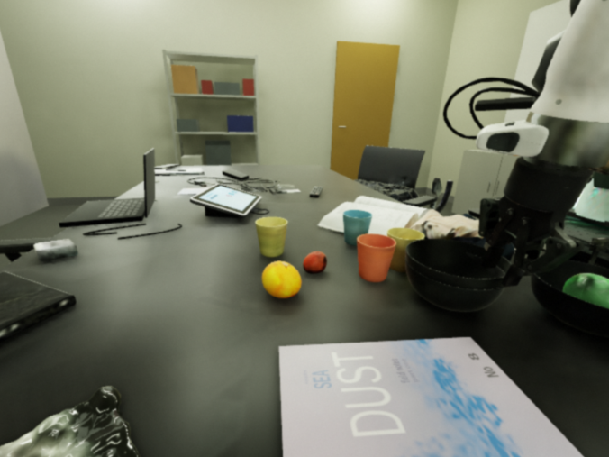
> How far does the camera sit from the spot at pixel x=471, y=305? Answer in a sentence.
The estimated depth of the spot at pixel x=471, y=305 from the camera is 18.4 inches.
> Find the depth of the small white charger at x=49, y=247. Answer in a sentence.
The small white charger at x=49, y=247 sits 25.2 inches from the camera.
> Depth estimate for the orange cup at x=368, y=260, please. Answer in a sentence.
In camera coordinates, the orange cup at x=368, y=260 has a depth of 22.6 inches.
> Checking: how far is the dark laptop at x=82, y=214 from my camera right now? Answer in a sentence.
From where the picture was taken, the dark laptop at x=82, y=214 is about 36.2 inches away.
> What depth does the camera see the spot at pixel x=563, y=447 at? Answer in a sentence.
The scene depth at the spot at pixel x=563, y=447 is 11.4 inches.
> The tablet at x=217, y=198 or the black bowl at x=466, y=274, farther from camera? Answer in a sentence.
For the tablet at x=217, y=198 versus the black bowl at x=466, y=274, the deeper object is the tablet.
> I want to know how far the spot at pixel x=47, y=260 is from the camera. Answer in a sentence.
The camera sees the spot at pixel x=47, y=260 at a depth of 25.2 inches.
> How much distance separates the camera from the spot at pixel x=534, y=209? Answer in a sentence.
Relative to the camera, the spot at pixel x=534, y=209 sits at a depth of 14.8 inches.
